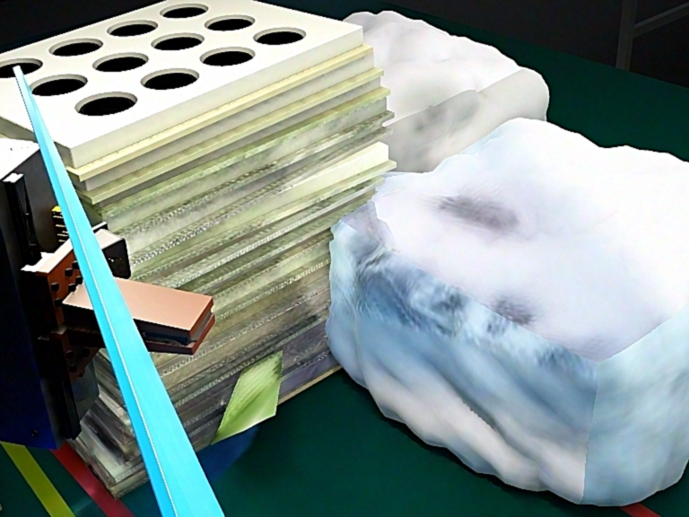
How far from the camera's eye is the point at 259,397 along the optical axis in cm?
86.7

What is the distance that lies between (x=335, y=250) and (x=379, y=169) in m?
0.098

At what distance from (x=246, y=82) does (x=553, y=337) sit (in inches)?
13.08

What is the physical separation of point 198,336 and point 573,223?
1.850 ft

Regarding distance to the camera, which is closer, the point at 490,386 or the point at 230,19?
the point at 490,386

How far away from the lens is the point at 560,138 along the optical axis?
101.3 cm

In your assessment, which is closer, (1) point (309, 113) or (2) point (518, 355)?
(2) point (518, 355)

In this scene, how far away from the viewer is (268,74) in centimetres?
79.0

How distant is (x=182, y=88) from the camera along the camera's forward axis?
0.750 metres

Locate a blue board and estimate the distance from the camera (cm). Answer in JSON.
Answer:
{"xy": [176, 496], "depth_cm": 16.3}

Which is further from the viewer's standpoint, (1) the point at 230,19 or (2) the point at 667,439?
(1) the point at 230,19

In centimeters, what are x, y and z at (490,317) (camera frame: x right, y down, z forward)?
(12.5, 5.0, 78.4)

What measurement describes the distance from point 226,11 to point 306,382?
40.1cm

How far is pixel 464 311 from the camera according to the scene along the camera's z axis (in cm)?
79.9

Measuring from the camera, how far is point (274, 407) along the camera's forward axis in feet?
2.802

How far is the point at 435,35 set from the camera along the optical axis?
49.00 inches

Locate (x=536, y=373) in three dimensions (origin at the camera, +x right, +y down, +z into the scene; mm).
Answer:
(158, 95, 750)

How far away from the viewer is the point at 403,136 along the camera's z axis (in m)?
1.085
